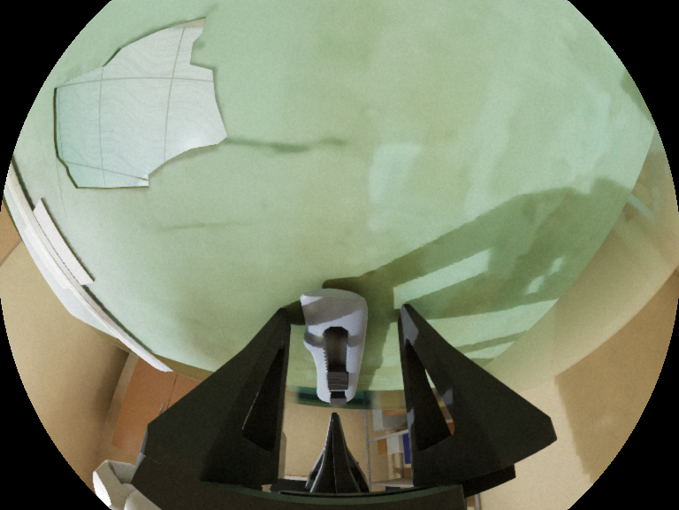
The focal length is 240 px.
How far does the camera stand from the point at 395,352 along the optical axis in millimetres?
131

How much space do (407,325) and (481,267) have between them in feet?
0.129

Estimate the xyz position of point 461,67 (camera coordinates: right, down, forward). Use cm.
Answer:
(3.1, -4.8, 4.1)

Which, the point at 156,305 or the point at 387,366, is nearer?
the point at 156,305

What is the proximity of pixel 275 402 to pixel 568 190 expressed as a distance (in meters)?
0.146

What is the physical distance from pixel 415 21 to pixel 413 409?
123 mm

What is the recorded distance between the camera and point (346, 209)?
69mm

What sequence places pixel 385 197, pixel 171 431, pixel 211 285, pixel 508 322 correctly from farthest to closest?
pixel 508 322 → pixel 211 285 → pixel 385 197 → pixel 171 431

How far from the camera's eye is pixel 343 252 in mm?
80

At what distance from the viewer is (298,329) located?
11.2 cm

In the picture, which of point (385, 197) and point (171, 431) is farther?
point (385, 197)

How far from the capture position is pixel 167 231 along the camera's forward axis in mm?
73

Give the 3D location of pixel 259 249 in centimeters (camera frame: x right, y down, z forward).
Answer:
(-2.8, -0.2, 7.9)

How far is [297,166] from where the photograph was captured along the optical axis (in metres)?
0.060

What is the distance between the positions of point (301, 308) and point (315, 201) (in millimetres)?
52

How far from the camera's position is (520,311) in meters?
0.110

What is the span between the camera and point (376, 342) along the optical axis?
4.76 inches
